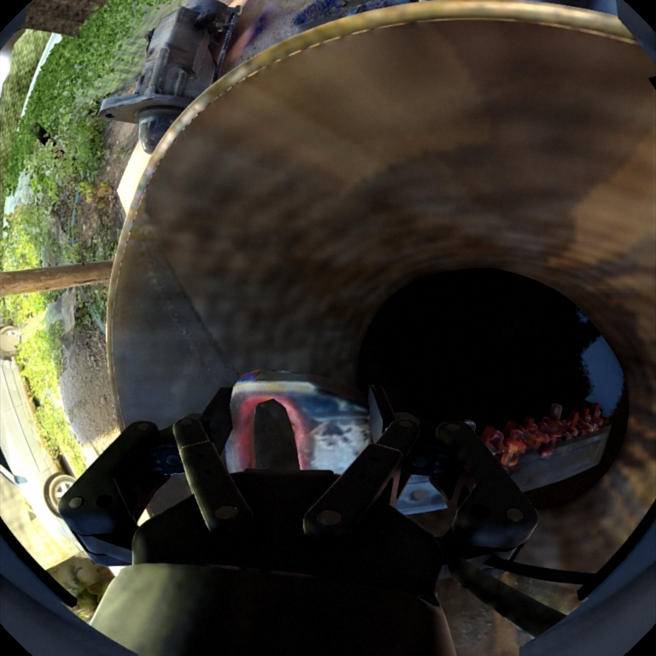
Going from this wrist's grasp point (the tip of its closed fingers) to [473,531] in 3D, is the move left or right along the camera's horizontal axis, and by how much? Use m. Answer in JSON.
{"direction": "right", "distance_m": 0.052}

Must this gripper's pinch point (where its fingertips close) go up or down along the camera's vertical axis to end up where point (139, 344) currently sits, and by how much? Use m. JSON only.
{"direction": "up", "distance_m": 0.029}

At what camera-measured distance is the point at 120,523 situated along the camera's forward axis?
0.061 metres

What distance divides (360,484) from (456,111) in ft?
0.340

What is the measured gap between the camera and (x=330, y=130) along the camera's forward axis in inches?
3.17

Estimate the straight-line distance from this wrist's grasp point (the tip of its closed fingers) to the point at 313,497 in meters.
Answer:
0.089

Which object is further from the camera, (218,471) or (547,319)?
(547,319)

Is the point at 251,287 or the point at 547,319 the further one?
the point at 547,319

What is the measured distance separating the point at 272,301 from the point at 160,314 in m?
0.074

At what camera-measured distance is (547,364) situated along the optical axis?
8.21 inches

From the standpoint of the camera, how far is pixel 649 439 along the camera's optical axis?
0.139m

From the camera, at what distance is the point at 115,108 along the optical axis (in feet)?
0.874

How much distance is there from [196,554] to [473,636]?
26.3 cm

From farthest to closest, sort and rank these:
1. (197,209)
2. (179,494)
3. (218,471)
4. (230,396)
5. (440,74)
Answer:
(179,494) → (230,396) → (197,209) → (218,471) → (440,74)

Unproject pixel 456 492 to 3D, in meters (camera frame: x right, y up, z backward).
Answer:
(0.045, -0.058, -0.090)

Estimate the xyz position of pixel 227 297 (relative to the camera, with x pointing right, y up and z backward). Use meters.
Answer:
(-0.061, 0.018, -0.177)

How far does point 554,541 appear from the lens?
0.183 m

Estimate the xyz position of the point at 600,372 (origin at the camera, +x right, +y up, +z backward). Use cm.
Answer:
(23.1, -3.8, -18.3)

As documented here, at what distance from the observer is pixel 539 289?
204 mm

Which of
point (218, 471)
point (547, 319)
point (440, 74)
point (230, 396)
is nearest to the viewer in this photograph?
point (440, 74)

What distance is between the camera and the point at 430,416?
270mm

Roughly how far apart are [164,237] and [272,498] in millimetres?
120

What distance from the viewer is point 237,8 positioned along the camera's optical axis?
0.319 metres

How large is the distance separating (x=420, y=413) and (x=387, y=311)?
4.08 inches

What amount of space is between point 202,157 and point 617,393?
0.330m

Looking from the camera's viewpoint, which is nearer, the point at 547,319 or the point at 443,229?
the point at 443,229

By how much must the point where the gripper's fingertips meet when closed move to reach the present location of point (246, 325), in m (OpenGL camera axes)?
(-0.040, 0.040, -0.033)
